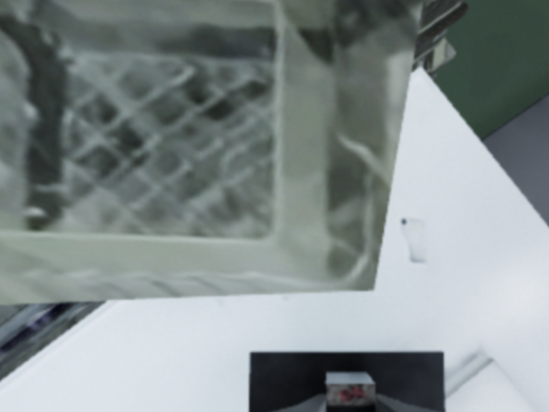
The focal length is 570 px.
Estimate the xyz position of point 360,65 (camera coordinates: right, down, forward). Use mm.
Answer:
(25, -39, 164)

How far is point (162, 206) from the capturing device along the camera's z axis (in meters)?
0.162

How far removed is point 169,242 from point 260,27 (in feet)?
0.218

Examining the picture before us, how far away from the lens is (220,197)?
0.161 metres

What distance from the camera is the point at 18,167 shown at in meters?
0.167

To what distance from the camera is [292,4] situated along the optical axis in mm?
168

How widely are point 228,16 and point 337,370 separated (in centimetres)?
12.8

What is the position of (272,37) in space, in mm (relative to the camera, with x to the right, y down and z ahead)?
(0, -47, 167)

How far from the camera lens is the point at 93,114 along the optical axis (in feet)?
0.549

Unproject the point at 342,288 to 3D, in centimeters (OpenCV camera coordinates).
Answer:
(1.9, 2.3, 15.5)

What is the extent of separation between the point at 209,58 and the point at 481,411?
0.562 ft

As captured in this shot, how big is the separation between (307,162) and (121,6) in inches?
2.72

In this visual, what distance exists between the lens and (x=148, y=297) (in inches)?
6.22

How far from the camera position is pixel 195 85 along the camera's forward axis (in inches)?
6.55

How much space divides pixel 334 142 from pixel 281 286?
4.3 cm

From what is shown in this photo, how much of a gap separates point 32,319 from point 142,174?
0.463ft

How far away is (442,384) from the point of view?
0.205m

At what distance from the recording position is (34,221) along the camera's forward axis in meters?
0.164
